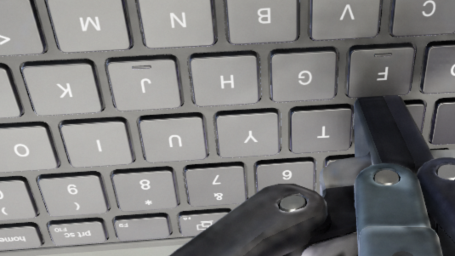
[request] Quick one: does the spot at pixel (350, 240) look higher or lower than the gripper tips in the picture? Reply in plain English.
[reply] The spot at pixel (350, 240) is lower in the picture.
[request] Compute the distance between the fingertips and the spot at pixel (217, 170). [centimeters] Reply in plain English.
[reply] Roughly 4.4 centimetres.
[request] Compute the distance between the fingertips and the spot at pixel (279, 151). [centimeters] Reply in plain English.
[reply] Roughly 2.8 centimetres.
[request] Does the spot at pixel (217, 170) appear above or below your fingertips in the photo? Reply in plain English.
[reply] In the photo, the spot at pixel (217, 170) is below the fingertips.
